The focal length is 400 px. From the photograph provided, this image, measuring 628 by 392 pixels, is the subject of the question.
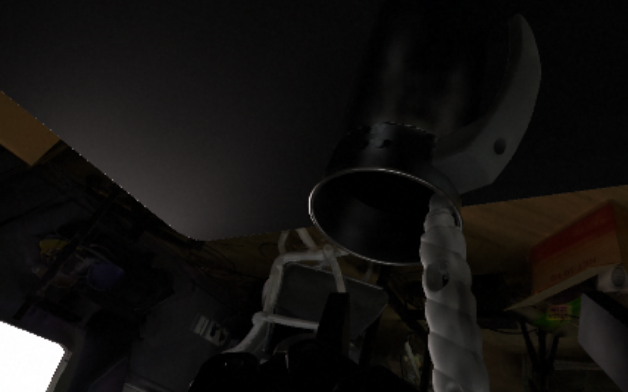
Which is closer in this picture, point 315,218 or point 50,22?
point 315,218

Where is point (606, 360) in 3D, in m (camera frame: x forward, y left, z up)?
(0.117, -0.095, -0.054)

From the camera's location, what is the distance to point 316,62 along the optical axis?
0.42 meters

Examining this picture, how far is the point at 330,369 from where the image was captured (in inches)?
3.71

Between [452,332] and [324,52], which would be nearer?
[452,332]

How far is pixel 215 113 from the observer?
0.53 m

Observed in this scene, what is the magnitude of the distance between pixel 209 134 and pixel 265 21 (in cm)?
20.1

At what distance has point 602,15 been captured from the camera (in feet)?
0.98

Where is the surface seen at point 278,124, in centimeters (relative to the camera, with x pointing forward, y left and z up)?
(50.8, 4.0, 8.8)

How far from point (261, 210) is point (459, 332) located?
54.5 cm

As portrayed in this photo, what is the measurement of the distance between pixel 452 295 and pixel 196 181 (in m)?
0.56

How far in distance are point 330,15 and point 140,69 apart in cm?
25.6

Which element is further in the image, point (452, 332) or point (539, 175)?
point (539, 175)

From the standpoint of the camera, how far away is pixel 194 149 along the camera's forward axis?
59.8 centimetres

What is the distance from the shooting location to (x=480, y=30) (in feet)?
0.90

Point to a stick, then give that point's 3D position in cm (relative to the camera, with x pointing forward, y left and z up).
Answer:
(455, 373), at (13.7, -5.1, -6.4)

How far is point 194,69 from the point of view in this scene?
486 mm

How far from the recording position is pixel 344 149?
0.21 m
